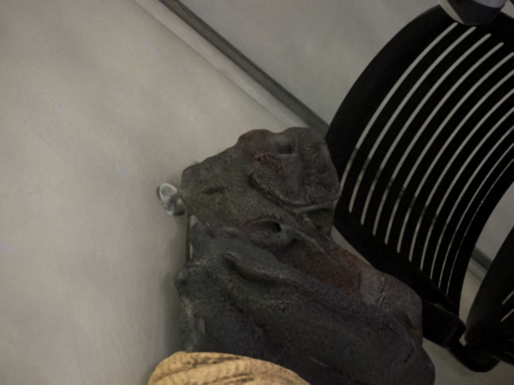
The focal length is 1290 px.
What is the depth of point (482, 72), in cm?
211.7
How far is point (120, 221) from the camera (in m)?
1.74
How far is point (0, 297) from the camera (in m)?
1.48
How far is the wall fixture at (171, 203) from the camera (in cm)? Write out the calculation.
Real size ≈ 5.5 cm
Edges: (161, 183), (179, 217)
Size in the image = √((179 - 161)² + (217 - 183)²) = 38 px
Distance from the camera = focal length × real size / size in the image = 1290 × 5.5 / 38 = 186.7 cm
